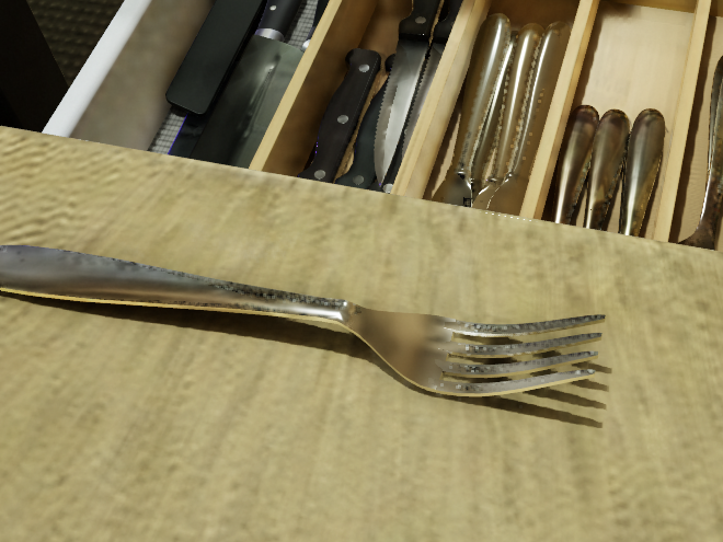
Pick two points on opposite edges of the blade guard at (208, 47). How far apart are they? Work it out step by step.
Actual size ≈ 2.7 cm
Opposite edges: (194, 40), (234, 60)
Size in pixels = √((234 − 194)² + (60 − 40)²) = 45 px
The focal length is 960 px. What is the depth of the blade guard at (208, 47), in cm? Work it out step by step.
Depth = focal length × actual size / size in pixels = 960 × 2.7 / 45 = 57.6 cm
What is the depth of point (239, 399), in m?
0.269
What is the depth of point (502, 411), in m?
0.262
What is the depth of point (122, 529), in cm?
25.0
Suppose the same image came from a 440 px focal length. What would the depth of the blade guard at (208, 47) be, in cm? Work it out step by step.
Depth = focal length × actual size / size in pixels = 440 × 2.7 / 45 = 26.4 cm
